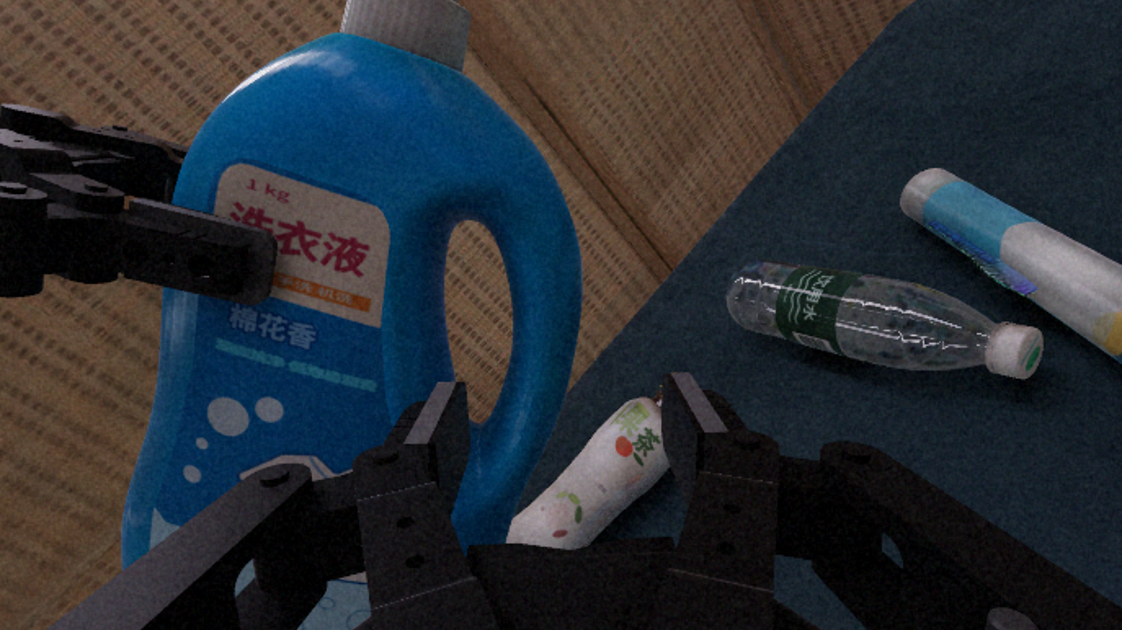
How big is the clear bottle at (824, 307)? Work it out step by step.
Real size ≈ 19.4 cm
Opposite edges: (728, 286), (986, 343)
Size in pixels = √((986 - 728)² + (343 - 286)²) = 264 px
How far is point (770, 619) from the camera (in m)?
0.060
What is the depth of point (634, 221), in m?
0.964
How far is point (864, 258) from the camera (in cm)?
52.2
